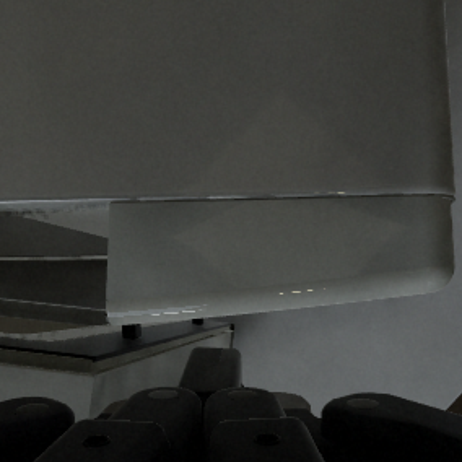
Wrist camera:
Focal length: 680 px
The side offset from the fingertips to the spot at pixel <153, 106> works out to 2.2 cm to the left.
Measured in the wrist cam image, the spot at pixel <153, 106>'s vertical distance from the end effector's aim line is 7.0 cm up.
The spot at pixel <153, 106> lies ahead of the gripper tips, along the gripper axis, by 5.1 cm.
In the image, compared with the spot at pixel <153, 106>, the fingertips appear lower.
